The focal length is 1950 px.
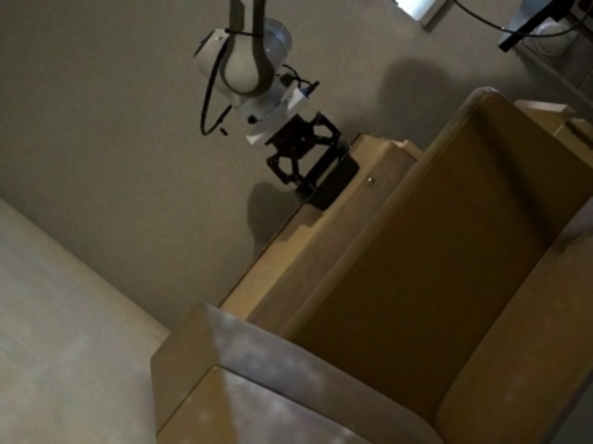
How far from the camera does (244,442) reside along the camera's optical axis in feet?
7.500

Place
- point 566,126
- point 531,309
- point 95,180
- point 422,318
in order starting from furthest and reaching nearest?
point 95,180 > point 566,126 > point 422,318 > point 531,309

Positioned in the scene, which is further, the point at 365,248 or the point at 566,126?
the point at 566,126

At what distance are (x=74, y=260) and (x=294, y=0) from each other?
68.5 cm

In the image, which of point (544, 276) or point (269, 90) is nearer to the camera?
point (544, 276)

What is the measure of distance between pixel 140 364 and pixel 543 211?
739mm

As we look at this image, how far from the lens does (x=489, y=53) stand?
3.974 m

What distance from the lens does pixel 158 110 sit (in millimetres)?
3927

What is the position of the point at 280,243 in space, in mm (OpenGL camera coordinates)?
(-30, -42, -3776)

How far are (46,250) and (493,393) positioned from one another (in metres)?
1.088

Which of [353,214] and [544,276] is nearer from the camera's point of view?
[544,276]

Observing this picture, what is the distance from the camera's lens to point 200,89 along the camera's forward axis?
12.894ft

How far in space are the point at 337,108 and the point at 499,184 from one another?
2.352ft

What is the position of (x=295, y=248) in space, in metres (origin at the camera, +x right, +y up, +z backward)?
(-0.001, -0.048, -3.599)

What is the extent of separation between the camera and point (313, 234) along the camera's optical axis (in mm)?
3546

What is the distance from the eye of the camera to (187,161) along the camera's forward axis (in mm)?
3945

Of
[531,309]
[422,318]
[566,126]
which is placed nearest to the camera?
[531,309]

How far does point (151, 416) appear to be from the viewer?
117.42 inches

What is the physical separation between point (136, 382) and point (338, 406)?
18.42 inches

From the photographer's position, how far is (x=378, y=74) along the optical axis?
395.9 centimetres

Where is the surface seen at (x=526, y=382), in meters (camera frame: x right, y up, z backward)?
(0.344, -0.240, -2.910)

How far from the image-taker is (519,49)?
3.967 metres

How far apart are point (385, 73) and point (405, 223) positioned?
0.720 m
